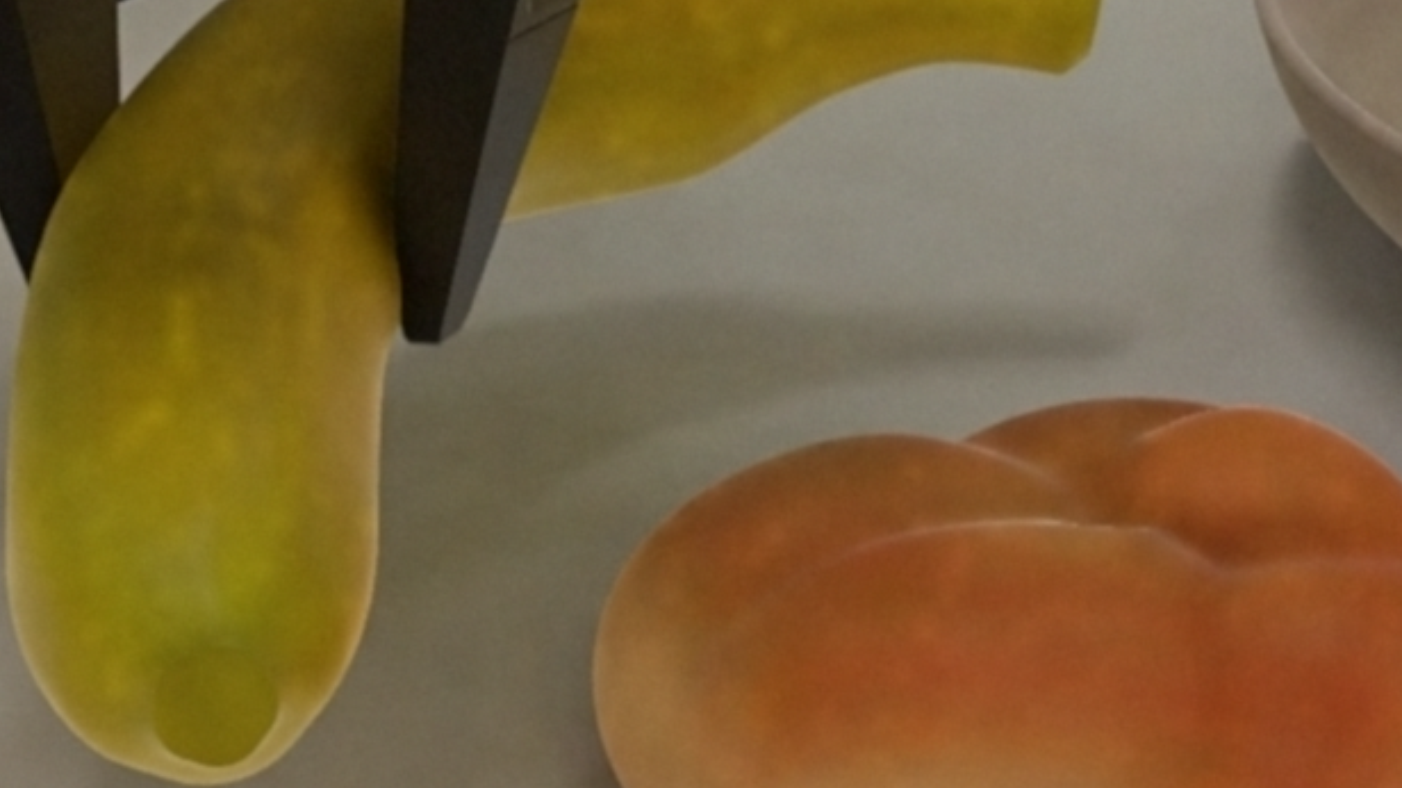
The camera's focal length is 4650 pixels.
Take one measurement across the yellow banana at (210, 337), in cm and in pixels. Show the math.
Actual span ≈ 3.6 cm
Edges: (23, 319), (386, 355)
Span in the image = √((386 - 23)² + (355 - 319)²) = 365 px
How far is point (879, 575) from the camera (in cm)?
41.1
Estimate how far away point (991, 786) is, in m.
0.39
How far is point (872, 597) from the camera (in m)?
0.41
